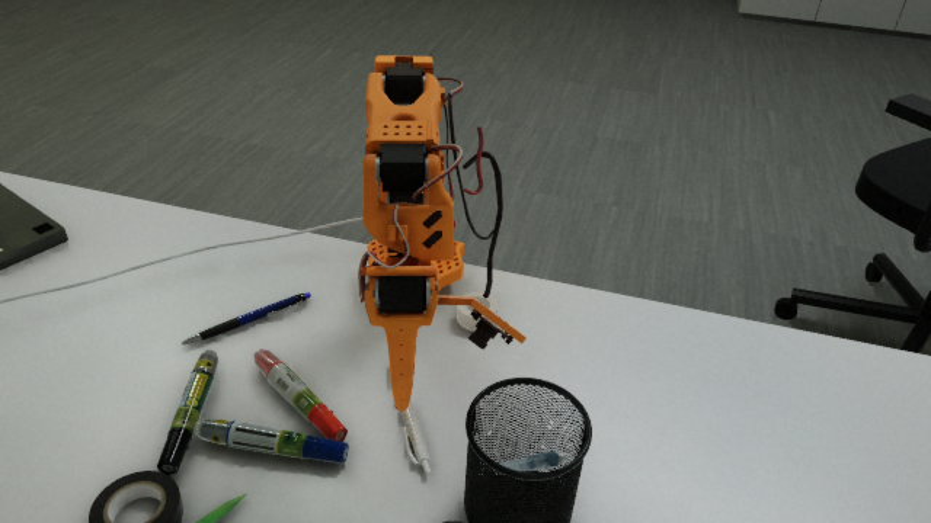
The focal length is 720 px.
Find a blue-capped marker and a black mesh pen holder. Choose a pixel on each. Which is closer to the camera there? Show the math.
Blue-capped marker: pixel (265, 442), depth ≈ 59.9 cm
Black mesh pen holder: pixel (557, 506), depth ≈ 51.3 cm
Compare the depths: 51.3 < 59.9
Answer: black mesh pen holder
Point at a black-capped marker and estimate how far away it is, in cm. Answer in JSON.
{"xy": [198, 387], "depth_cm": 64.2}
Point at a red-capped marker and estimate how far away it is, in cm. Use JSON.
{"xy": [285, 381], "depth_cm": 65.1}
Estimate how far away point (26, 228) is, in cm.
83.7
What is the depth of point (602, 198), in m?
2.408
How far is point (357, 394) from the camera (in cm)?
67.0
